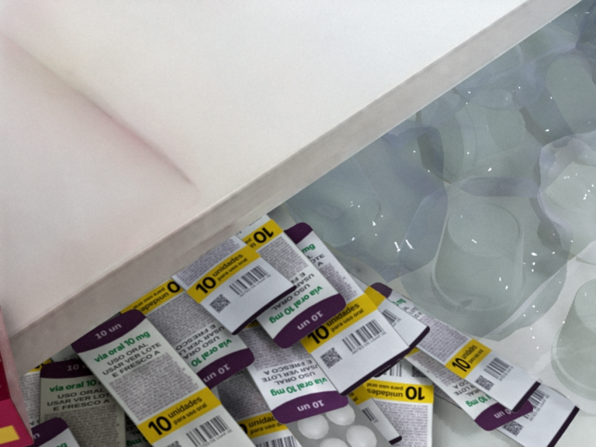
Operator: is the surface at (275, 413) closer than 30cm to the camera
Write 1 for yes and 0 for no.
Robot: 0
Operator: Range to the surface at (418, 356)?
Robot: Around 71.0cm
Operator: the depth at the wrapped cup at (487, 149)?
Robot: Around 73.8cm
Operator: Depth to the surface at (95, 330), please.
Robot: Around 67.2cm
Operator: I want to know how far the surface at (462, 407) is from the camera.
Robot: Around 68.5cm
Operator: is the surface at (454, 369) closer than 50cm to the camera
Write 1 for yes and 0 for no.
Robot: 0
